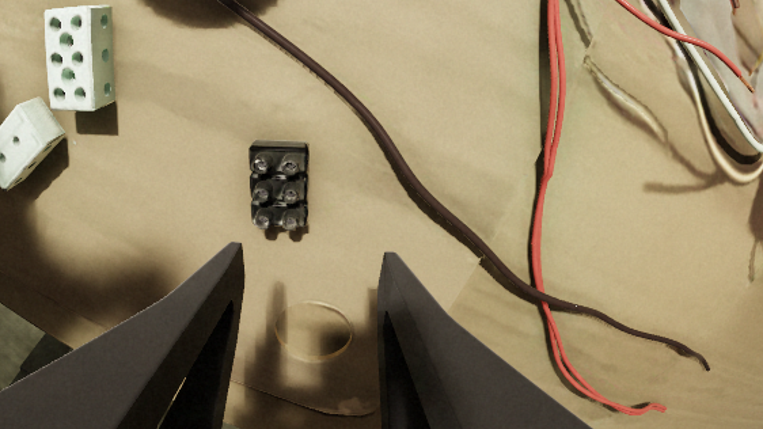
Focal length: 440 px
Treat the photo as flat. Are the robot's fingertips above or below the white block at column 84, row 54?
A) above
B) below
B
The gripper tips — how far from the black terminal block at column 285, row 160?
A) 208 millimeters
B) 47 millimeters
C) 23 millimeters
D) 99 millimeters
B
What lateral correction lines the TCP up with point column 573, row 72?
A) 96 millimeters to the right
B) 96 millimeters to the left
A
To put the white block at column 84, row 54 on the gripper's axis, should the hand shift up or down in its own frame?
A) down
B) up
B
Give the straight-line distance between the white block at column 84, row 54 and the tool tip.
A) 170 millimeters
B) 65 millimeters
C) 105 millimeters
C
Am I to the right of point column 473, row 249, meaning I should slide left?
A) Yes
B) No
B
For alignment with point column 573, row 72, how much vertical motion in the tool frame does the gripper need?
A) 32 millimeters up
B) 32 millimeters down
A
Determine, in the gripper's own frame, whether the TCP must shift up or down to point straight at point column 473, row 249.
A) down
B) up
A
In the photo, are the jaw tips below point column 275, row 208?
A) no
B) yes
B
